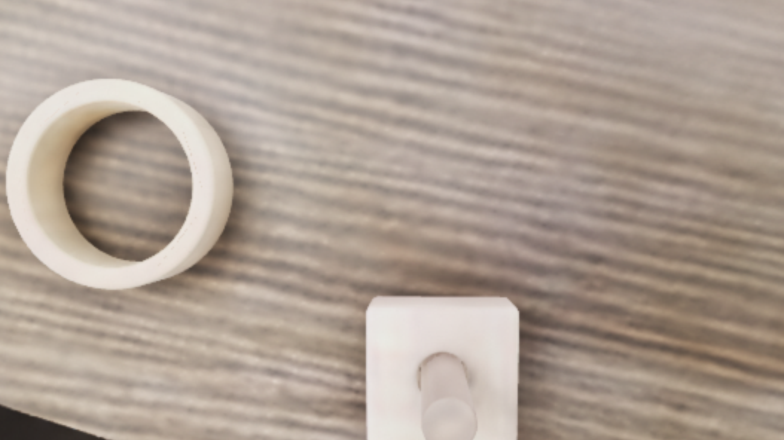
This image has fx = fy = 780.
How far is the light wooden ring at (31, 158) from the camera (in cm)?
14.9
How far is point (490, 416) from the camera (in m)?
0.154
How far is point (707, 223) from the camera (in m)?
0.167
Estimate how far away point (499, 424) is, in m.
0.155
